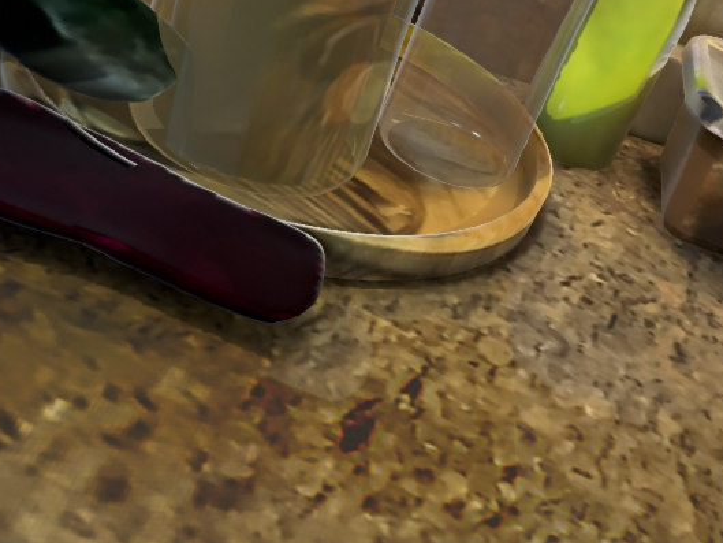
| the clear jar near (450,119) camera range | 55.7 cm. |
| real distance pixel (368,465) to the clear jar near (450,119) | 20.2 cm. |
| distance from camera to pixel (597,330) | 52.7 cm. |
